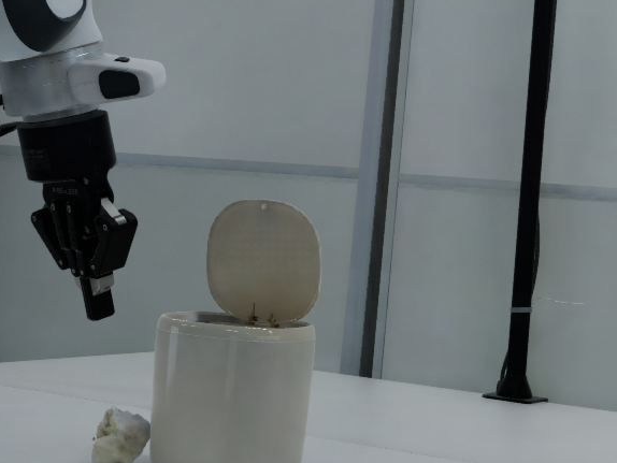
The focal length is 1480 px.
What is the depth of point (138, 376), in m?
1.996
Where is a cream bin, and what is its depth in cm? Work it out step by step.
Pixel: (232, 428)
Endpoints: (155, 336), (314, 350)
Size in pixels = √((314 − 155)² + (350 − 336)²) = 160 px
Real size ≈ 13.9 cm
Depth = focal length × real size / size in pixels = 1480 × 13.9 / 160 = 128.6 cm
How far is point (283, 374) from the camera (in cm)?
125.7
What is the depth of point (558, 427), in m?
1.834
